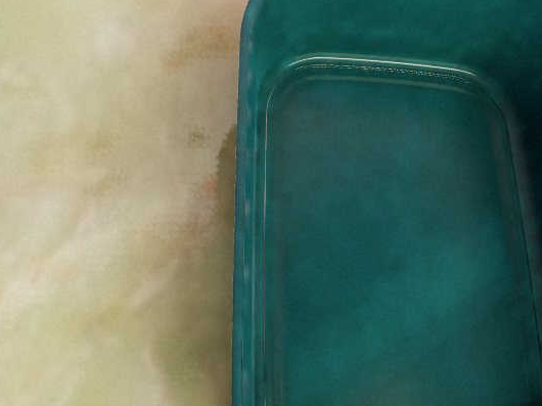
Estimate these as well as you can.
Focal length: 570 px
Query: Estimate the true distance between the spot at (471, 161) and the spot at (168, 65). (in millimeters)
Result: 161
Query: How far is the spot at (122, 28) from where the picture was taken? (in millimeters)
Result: 289
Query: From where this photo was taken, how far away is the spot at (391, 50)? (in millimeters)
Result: 293
